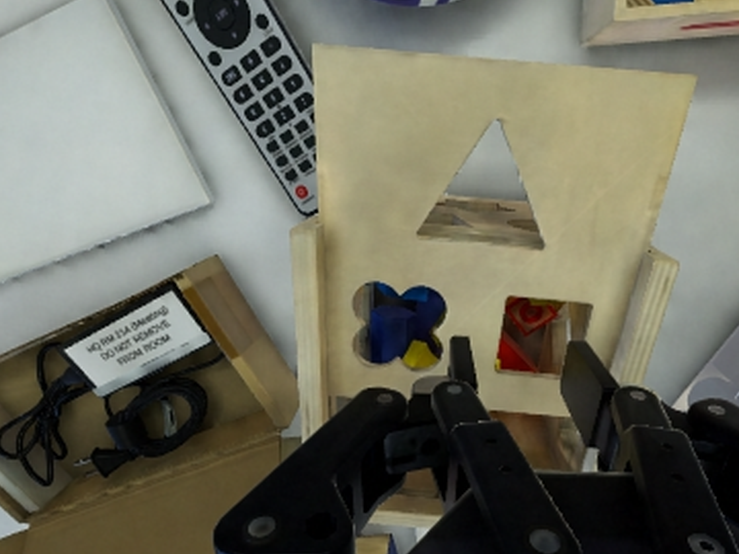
From the lens, the black power adapter cable at column 120, row 423 is about 14.3 inches away.
Measured in 3D, the distance from the spot at pixel column 212, row 370 to the black power adapter cable at column 120, row 423 is 3.1 inches.
Along the camera's viewing axis, the spot at pixel column 389, row 479 is 4.6 inches out.
In this image, the depth of the spot at pixel column 288, row 335 is roughly 13.7 inches.
From the look of it, the spot at pixel column 327, row 475 is 3.4 inches from the camera.
Of the spot at pixel column 428, row 382 and the spot at pixel column 212, row 370, the more remote from the camera is the spot at pixel column 212, row 370.
The actual distance between the spot at pixel column 300, row 360 and the spot at pixel column 288, row 335 is close to 6.4 inches.
